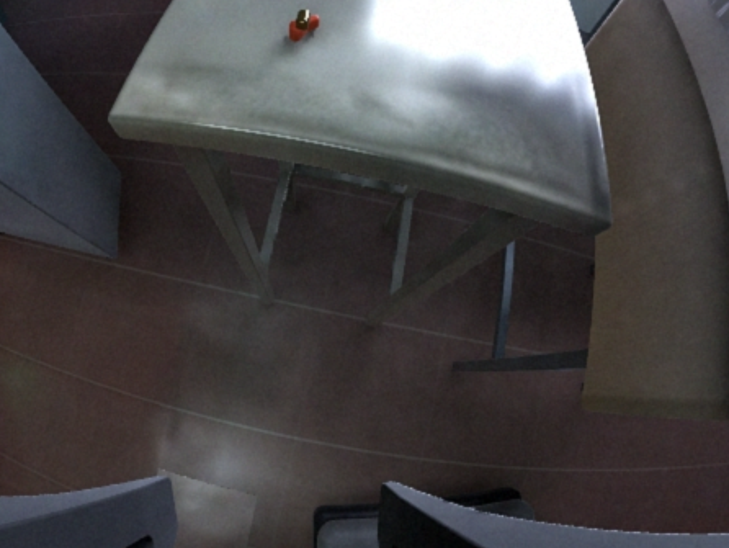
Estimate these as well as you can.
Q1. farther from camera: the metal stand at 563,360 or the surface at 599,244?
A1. metal stand at 563,360

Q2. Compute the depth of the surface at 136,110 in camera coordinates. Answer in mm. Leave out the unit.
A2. 190

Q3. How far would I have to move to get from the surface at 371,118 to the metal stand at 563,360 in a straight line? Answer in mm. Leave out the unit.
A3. 463

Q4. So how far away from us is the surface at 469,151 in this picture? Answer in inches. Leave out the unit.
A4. 8.4

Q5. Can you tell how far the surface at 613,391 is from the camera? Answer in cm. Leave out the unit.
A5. 30.6

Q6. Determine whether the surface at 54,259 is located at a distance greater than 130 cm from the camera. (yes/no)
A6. No.

